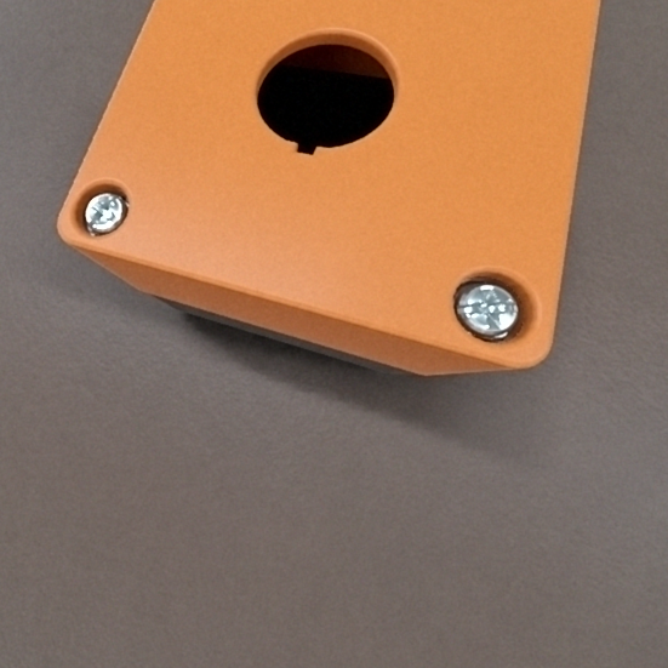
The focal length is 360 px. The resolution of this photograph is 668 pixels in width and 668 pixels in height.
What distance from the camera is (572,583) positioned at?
0.117 m

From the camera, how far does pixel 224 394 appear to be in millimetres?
107

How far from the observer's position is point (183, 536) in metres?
0.101

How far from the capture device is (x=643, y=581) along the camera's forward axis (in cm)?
11.9

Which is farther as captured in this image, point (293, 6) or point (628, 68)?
point (628, 68)

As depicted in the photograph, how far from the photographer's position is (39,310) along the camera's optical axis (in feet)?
0.326

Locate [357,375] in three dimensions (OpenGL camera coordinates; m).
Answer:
(0.002, -0.010, -0.115)

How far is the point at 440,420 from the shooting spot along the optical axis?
0.117m

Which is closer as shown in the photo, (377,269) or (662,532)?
(377,269)

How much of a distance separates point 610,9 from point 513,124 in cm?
13.1

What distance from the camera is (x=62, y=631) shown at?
9.3 cm

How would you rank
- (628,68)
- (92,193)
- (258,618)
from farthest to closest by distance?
(628,68)
(258,618)
(92,193)

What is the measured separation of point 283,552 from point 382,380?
54 millimetres

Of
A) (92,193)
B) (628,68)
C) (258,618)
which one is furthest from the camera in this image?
(628,68)

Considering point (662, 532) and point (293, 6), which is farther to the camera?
point (662, 532)

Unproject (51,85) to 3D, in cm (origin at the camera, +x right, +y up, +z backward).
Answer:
(-11.6, 10.3, -10.9)

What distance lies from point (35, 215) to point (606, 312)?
0.183 metres

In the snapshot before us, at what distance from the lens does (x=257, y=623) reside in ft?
0.336

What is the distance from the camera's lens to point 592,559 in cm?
11.8

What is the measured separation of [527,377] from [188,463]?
9.7 centimetres

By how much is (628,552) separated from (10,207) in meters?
0.209

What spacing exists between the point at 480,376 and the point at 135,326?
10.3 centimetres

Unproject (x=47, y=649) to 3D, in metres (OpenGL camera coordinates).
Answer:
(-0.081, -0.086, -0.092)
